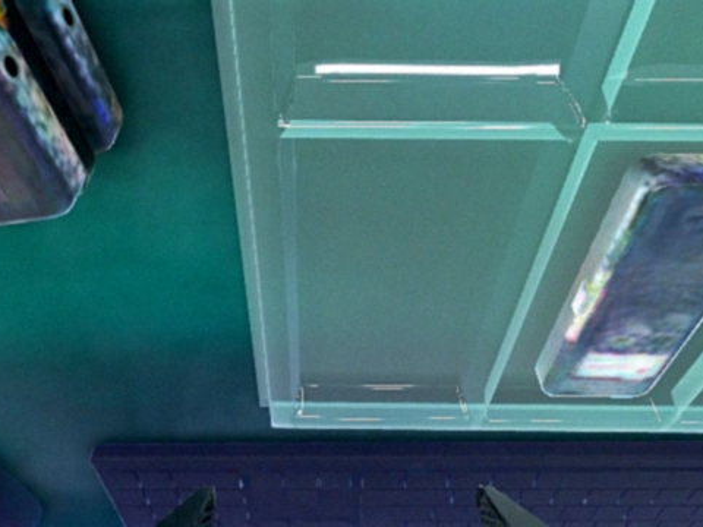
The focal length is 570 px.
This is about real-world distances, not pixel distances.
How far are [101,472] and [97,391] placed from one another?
0.07 m

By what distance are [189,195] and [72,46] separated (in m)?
0.06

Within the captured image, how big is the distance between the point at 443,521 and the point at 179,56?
0.992ft

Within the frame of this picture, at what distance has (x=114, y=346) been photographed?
0.24m

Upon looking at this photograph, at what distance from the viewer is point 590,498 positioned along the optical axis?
1.078 ft

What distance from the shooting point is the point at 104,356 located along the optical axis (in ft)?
0.81

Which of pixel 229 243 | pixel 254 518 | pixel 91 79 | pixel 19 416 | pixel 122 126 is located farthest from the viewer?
pixel 254 518

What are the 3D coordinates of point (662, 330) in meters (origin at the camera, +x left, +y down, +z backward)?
(-0.114, 0.024, -0.217)

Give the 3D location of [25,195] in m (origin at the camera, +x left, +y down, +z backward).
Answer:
(0.076, -0.016, -0.128)

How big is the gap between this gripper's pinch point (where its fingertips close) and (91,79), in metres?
0.12

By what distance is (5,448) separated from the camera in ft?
1.00

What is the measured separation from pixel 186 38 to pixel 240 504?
0.873 feet

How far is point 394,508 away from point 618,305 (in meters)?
0.19

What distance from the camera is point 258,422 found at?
29.2 centimetres

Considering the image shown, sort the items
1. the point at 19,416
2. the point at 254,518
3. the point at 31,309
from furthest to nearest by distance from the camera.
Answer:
the point at 254,518 > the point at 19,416 > the point at 31,309

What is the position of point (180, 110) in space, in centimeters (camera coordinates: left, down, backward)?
(5.0, -4.5, -16.5)

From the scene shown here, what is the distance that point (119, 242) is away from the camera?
0.20 meters

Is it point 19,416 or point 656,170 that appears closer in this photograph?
point 656,170

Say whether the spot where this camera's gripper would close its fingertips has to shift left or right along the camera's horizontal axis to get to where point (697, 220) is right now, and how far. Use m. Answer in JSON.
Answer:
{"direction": "right", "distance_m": 0.108}

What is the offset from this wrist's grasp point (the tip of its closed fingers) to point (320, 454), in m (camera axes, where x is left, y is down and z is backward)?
(0.014, 0.050, -0.173)

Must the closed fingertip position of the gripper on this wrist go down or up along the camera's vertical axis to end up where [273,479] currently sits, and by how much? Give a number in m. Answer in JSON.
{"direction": "down", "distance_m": 0.067}

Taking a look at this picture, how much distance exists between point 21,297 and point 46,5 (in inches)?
5.20

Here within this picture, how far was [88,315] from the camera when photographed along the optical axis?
22.8cm

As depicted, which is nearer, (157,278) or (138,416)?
(157,278)

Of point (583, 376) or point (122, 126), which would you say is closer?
point (122, 126)

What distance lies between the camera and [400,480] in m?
0.31

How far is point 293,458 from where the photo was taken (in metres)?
0.30
